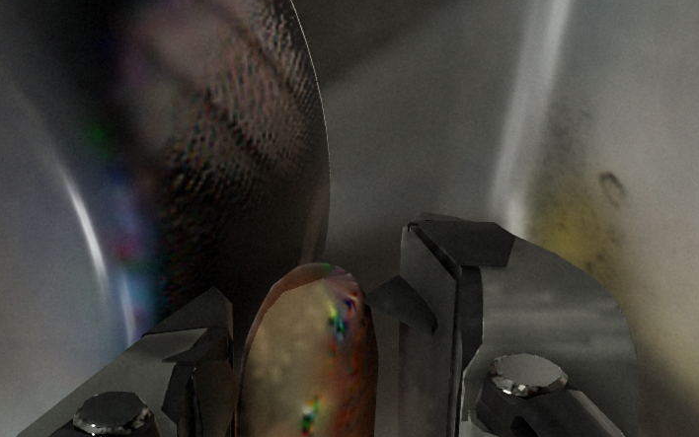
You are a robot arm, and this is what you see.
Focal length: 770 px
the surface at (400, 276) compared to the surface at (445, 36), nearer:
the surface at (400, 276)
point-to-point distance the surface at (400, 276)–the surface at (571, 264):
2.5 centimeters
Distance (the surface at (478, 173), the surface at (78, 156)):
24.9 centimeters
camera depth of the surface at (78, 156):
11.2 centimeters
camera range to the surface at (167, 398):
9.7 centimeters
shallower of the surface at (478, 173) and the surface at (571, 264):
the surface at (571, 264)
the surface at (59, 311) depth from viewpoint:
13.5 centimeters
